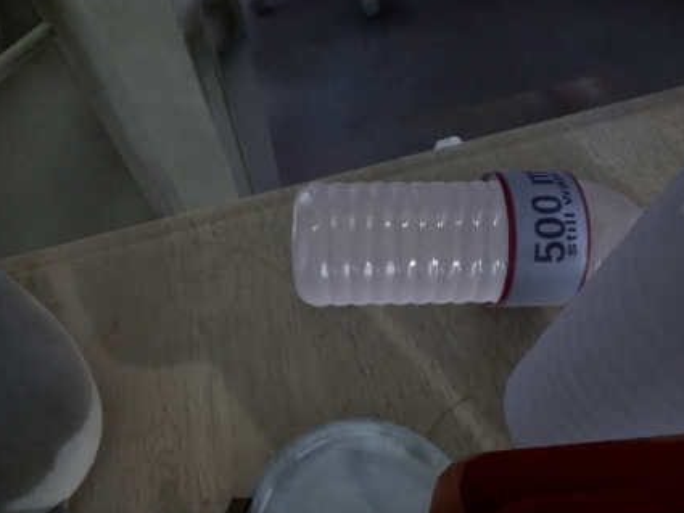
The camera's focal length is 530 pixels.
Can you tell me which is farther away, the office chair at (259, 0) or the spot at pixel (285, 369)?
the office chair at (259, 0)
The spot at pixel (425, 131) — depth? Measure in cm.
roughly 151.3 cm
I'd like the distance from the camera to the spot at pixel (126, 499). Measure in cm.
roughly 22.8 cm
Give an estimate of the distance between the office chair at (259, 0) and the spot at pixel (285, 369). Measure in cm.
roughly 178.3 cm
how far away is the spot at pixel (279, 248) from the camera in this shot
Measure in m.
roughly 0.288 m
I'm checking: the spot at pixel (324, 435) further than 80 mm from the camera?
yes
